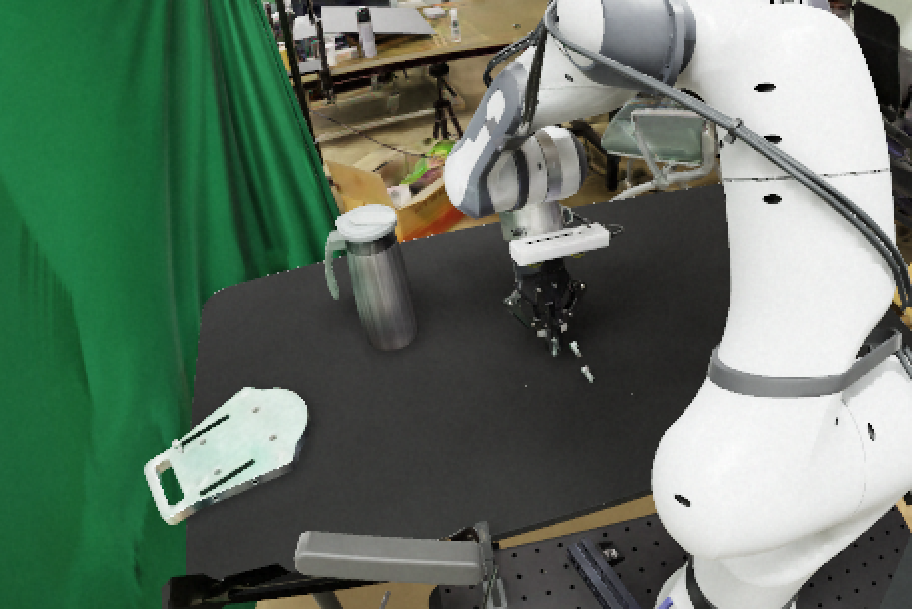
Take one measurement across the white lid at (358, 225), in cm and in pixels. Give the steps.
True size ≈ 8.5 cm
Edges: (339, 232), (394, 213)
Size in the image = √((394 − 339)² + (232 − 213)²) = 58 px
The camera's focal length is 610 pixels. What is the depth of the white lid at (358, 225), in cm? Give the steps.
Distance = focal length × true size / size in the image = 610 × 8.5 / 58 = 89.4 cm
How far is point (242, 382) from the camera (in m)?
0.98
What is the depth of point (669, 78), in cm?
33.5
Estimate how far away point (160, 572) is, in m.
1.05
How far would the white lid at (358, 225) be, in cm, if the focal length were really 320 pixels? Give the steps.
Distance = focal length × true size / size in the image = 320 × 8.5 / 58 = 46.9 cm
